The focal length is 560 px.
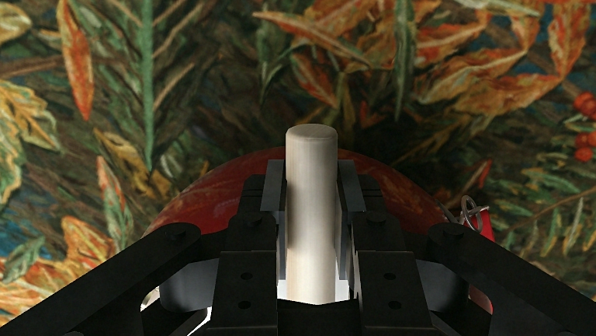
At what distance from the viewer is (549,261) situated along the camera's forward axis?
338mm

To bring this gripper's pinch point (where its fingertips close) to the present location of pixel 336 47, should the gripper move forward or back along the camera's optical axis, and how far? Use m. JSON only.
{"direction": "forward", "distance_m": 0.114}

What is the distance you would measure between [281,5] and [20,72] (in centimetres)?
14.4

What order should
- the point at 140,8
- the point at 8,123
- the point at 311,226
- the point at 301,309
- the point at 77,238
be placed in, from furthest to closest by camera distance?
1. the point at 77,238
2. the point at 8,123
3. the point at 140,8
4. the point at 311,226
5. the point at 301,309

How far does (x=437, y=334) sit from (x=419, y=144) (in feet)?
0.75

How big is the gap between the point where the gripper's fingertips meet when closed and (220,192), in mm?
71

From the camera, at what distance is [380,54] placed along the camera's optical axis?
29.6cm

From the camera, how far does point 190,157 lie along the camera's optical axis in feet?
1.04

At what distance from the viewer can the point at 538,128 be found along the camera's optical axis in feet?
1.02

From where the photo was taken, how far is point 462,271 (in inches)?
5.01

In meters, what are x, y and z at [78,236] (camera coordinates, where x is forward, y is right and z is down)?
(0.334, -0.131, 0.040)

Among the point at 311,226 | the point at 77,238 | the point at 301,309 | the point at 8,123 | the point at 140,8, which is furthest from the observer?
the point at 77,238

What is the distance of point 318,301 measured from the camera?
17.4 centimetres

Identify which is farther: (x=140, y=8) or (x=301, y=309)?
(x=140, y=8)

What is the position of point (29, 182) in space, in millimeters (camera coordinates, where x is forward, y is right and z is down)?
(322, -154, 8)

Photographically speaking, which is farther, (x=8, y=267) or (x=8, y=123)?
(x=8, y=267)

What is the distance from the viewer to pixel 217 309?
10.3cm

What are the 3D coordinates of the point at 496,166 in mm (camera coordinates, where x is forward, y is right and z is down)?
(318, 112, -1)

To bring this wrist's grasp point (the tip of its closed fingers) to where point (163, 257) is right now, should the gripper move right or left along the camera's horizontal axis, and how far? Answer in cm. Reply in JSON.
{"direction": "left", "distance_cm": 3.5}

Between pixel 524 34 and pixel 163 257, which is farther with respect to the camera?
pixel 524 34

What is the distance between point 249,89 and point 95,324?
20.5 centimetres

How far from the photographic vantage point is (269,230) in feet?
0.45

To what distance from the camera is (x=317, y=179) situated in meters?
0.16

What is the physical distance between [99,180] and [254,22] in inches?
4.98

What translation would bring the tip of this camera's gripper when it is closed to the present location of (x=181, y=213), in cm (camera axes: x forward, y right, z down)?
(6.3, -5.4, 1.1)

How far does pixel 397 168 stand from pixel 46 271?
22.0 cm

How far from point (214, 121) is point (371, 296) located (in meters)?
0.22
